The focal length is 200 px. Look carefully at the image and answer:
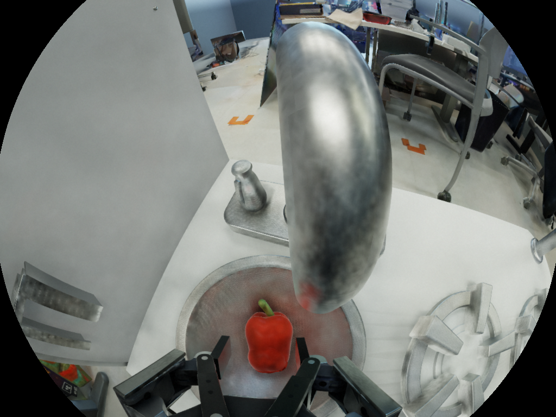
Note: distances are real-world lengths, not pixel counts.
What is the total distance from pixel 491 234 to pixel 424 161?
85.6 centimetres

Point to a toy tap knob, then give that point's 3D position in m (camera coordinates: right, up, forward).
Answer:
(248, 188), at (-0.024, 0.016, 0.157)

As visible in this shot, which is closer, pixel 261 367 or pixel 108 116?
pixel 108 116

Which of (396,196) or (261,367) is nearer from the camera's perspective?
(261,367)

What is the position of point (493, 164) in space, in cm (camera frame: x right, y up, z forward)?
(147.1, 30.2, 71.6)

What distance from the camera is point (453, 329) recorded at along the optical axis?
100 millimetres

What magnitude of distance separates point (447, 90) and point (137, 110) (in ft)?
2.642

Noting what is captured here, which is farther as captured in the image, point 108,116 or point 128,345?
point 128,345

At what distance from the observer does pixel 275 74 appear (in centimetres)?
118.9

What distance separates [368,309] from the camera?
5.29 inches

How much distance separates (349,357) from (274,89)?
5.499 feet

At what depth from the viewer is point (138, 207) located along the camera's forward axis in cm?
13.6

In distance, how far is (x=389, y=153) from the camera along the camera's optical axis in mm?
25

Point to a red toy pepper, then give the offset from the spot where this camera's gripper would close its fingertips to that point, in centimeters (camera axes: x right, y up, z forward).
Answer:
(263,348), offset (0.0, -0.5, 0.0)

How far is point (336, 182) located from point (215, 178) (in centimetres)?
23.3

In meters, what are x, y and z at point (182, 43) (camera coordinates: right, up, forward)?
(-0.089, 0.154, 0.121)

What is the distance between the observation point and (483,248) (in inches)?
5.24

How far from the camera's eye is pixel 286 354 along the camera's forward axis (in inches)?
5.75

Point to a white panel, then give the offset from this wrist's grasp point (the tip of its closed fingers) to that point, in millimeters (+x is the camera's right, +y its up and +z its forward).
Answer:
[125, 363], offset (-151, -47, -27)

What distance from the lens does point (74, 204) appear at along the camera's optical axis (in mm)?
79
